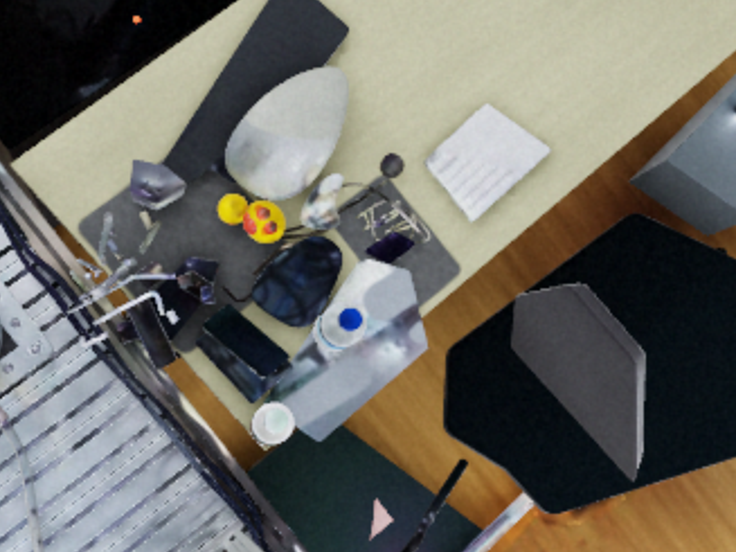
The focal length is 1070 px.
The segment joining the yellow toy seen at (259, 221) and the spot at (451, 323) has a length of 0.92 meters.
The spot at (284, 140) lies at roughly 1.60 meters from the camera.
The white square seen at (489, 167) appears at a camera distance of 1.70 meters.
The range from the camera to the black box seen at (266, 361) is 1.56 meters.
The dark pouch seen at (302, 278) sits 1.61 meters from the camera.
